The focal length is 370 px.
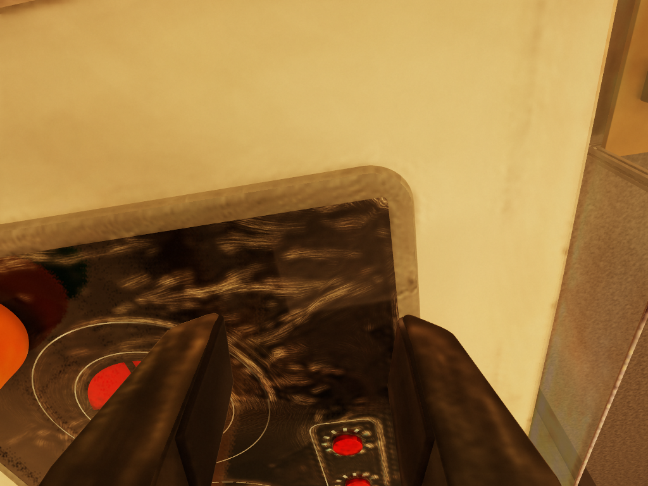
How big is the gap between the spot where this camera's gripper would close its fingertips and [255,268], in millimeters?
34

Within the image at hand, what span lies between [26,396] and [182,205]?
0.361ft

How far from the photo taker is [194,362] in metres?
0.067

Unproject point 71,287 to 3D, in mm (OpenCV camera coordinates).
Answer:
(-78, 14, 115)

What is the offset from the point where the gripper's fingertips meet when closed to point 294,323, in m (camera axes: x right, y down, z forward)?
(-0.006, 0.002, 0.036)

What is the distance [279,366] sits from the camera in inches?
5.31

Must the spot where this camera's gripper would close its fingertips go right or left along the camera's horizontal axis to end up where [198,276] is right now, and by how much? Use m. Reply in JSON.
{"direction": "left", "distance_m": 0.034}

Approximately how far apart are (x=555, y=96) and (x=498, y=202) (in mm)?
29

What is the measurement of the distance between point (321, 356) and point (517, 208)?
0.261 feet

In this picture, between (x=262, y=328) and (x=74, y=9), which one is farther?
(x=262, y=328)

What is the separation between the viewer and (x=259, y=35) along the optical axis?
8.3 cm

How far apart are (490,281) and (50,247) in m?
0.133

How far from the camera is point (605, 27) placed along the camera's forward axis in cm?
8.3

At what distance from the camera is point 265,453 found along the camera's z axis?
16.5 centimetres

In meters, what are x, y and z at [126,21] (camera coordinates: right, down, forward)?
(-0.043, -0.048, 0.082)

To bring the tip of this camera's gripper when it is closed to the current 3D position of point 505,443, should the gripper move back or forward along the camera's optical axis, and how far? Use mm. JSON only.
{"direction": "back", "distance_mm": 35}

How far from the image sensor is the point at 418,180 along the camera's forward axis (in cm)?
10.2

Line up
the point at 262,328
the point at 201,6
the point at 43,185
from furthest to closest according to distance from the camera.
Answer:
the point at 262,328 > the point at 43,185 > the point at 201,6

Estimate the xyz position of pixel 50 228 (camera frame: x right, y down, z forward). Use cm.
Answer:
(-7.6, -0.4, 10.4)

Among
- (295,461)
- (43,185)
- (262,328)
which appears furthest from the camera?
(295,461)

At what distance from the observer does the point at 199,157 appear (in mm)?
98

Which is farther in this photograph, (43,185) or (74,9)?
(43,185)

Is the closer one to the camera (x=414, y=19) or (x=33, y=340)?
(x=414, y=19)

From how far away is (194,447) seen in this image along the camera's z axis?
0.203ft

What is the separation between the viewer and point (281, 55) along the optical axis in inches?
3.37

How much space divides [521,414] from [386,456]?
0.061 meters

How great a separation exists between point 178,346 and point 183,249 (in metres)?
0.043
